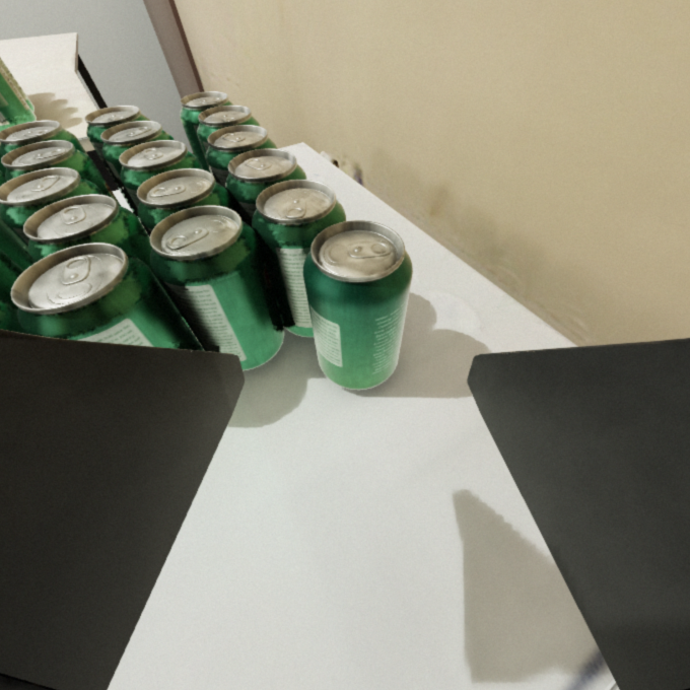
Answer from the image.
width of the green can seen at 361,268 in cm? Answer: 6.1 cm.
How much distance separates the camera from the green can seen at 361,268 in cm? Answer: 17.2 cm.
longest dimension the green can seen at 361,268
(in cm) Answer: 12.0 cm.
